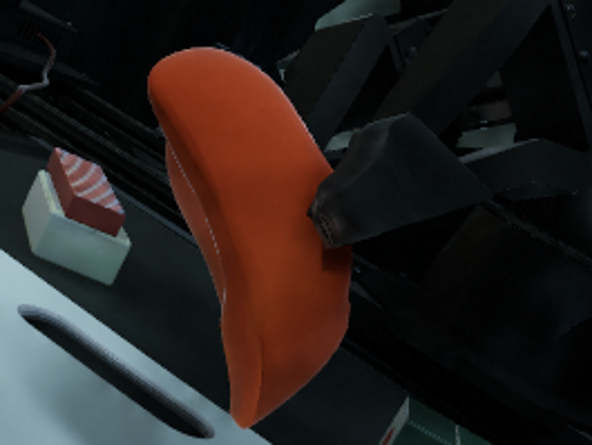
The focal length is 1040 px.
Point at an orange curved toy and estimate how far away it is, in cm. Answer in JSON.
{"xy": [269, 155], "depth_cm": 22.3}
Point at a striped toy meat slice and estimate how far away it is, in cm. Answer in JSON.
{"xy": [103, 211], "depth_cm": 44.1}
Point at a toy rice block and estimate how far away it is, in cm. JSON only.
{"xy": [79, 253], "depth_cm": 44.7}
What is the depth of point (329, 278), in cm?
23.4
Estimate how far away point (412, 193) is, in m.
0.231
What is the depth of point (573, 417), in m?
0.547
